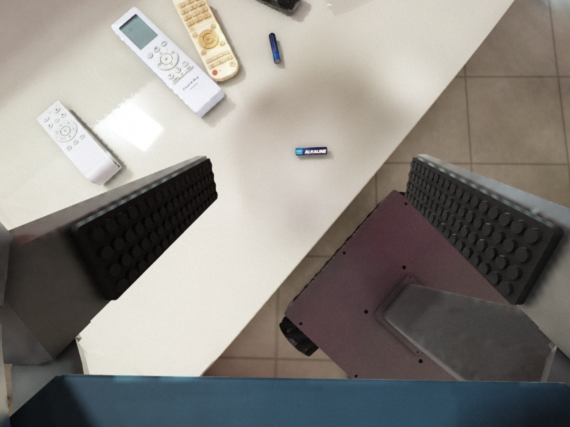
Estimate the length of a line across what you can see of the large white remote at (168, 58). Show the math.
Physical size: about 4.8 cm
Edges: (155, 73), (179, 48)
Apparent size = sqrt((179 - 155)^2 + (73 - 48)^2) = 35 px
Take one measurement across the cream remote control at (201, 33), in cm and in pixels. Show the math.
Physical size: about 4.4 cm
Edges: (191, 39), (218, 25)
Apparent size = sqrt((218 - 191)^2 + (39 - 25)^2) = 30 px
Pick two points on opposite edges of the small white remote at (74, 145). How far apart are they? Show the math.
Physical size: about 4.2 cm
Edges: (66, 154), (90, 132)
Apparent size = sqrt((90 - 66)^2 + (154 - 132)^2) = 33 px
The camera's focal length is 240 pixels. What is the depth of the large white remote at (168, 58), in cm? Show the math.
Depth = focal length * physical size / apparent size = 240 * 4.8 / 35 = 32.9 cm
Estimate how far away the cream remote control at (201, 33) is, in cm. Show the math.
Depth = focal length * physical size / apparent size = 240 * 4.4 / 30 = 35.2 cm
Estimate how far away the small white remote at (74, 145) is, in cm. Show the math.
Depth = focal length * physical size / apparent size = 240 * 4.2 / 33 = 30.5 cm
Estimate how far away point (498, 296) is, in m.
0.750
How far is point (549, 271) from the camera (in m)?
0.049
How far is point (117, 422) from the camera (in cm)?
1.8
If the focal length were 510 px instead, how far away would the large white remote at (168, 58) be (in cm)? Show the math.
Depth = focal length * physical size / apparent size = 510 * 4.8 / 35 = 69.9 cm
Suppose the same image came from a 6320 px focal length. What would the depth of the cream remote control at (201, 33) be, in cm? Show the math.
Depth = focal length * physical size / apparent size = 6320 * 4.4 / 30 = 926.9 cm
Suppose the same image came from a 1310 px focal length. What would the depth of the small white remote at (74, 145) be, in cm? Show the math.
Depth = focal length * physical size / apparent size = 1310 * 4.2 / 33 = 166.7 cm
